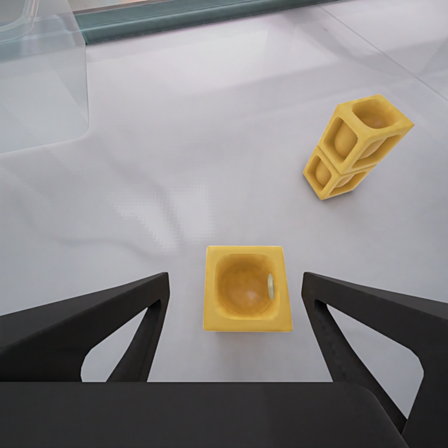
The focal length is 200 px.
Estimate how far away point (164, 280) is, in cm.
9.7
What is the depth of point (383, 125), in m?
0.175
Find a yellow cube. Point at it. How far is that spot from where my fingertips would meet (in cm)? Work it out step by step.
Where the fingertips would meet: pixel (235, 283), depth ≈ 10.5 cm
Yellow cube: pixel (361, 133), depth ≈ 16.0 cm
Ahead = object depth - fingertip depth = 16.0 - 10.5 = 5.5 cm
Right of the fingertips ≈ 10.2 cm
Down from the fingertips ≈ -10.2 cm
Total distance = √(ahead² + right² + down²) = √(5.5² + 10.2² + (-10.2)²) = 15.4 cm
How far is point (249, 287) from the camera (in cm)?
11.9
